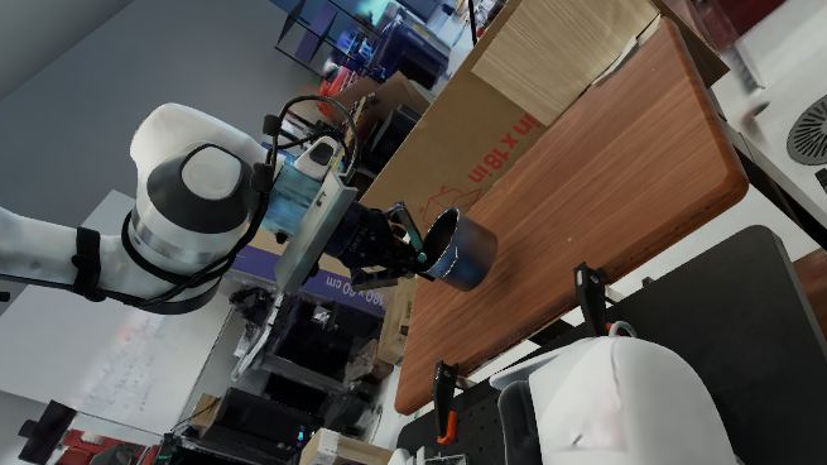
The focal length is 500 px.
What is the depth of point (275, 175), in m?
0.541
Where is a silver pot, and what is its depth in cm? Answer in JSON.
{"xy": [464, 267], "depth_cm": 62.3}
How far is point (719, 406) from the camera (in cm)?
36.7
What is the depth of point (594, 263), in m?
0.534
